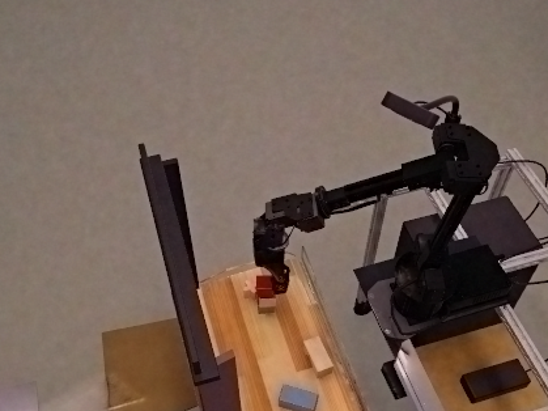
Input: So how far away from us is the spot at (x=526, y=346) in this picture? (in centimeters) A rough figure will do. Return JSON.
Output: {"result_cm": 114}
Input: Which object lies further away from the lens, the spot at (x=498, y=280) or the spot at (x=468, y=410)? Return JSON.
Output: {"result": "spot at (x=468, y=410)"}
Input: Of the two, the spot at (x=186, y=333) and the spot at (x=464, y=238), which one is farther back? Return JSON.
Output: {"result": "spot at (x=464, y=238)"}
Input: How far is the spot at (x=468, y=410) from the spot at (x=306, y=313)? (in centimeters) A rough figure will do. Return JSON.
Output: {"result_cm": 52}
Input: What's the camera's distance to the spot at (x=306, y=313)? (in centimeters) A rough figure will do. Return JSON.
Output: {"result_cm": 120}
